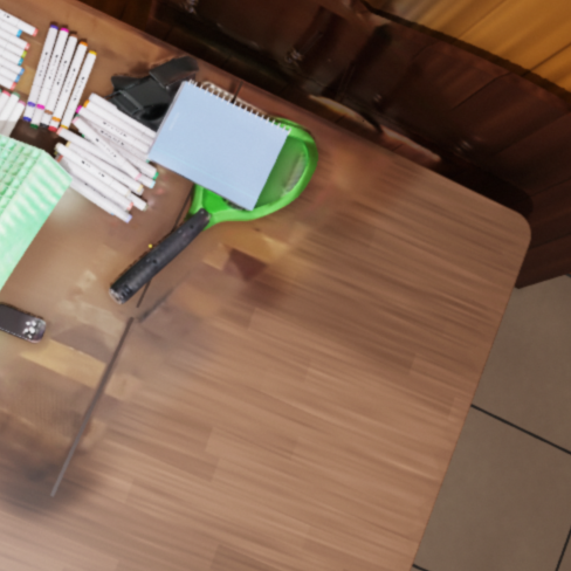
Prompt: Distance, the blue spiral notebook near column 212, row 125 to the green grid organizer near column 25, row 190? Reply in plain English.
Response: Around 0.39 meters, point to point.

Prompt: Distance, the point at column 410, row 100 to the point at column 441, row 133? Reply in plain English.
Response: Around 0.11 meters, point to point.

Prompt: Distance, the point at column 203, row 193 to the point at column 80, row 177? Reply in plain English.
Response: Around 0.22 meters, point to point.

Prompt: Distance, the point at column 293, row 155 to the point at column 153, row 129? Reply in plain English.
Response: Around 0.26 meters, point to point.

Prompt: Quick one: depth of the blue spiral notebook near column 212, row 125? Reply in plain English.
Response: 2.39 meters or so.

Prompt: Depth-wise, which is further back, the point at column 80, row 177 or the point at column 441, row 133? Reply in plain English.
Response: The point at column 441, row 133 is further away.

